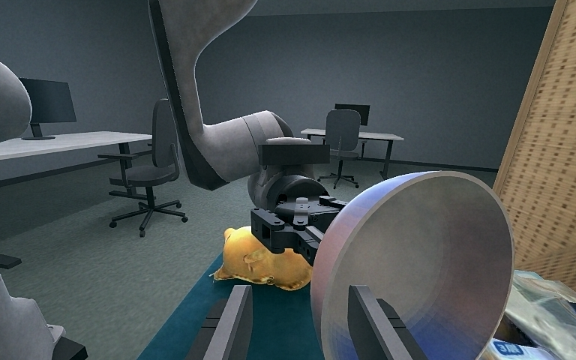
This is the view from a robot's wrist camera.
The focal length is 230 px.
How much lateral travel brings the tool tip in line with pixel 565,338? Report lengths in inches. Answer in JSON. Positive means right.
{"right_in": 14.1}
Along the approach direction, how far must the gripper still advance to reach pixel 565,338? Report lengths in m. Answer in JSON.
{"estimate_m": 0.178}
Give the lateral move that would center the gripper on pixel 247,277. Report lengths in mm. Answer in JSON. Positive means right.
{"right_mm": -86}
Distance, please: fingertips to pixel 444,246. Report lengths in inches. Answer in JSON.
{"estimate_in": 4.7}
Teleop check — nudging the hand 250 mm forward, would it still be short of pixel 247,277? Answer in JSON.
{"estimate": true}
